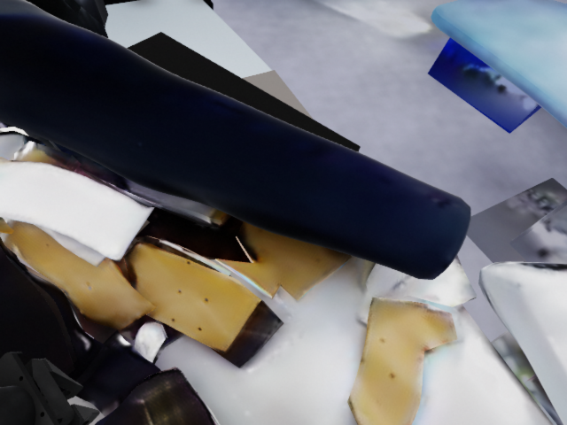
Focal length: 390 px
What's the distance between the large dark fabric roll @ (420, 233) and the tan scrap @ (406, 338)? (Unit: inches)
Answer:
8.0
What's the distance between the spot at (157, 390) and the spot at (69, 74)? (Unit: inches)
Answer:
16.7
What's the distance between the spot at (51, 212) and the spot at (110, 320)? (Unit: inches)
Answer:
6.7
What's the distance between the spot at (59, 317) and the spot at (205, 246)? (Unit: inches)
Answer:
8.3
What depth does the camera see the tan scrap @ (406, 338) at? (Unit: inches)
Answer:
23.5
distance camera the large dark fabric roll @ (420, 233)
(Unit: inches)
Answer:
19.1
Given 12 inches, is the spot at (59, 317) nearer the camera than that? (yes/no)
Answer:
no
